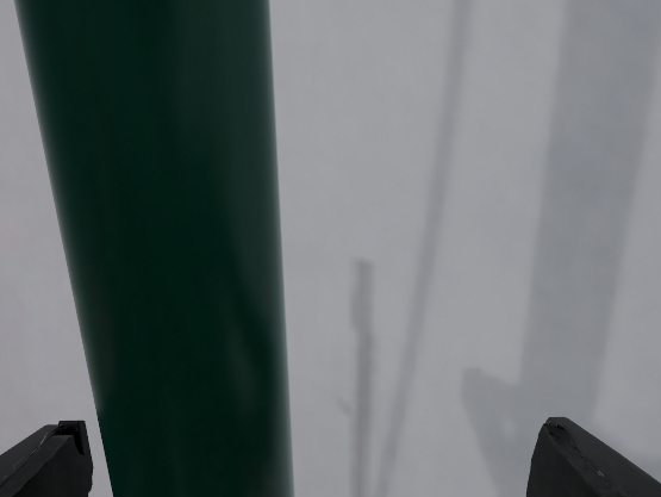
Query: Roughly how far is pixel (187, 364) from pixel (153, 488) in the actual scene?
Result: About 1.6 centimetres.
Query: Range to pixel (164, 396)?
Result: About 6.4 centimetres.
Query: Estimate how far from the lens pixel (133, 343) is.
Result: About 6.2 centimetres.
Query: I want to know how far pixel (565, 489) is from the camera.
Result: About 8.0 centimetres.
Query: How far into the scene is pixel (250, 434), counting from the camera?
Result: About 6.9 centimetres.
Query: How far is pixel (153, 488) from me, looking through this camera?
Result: About 6.9 centimetres.
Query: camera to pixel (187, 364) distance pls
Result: About 6.2 centimetres.
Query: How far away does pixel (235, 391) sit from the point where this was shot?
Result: About 6.6 centimetres.
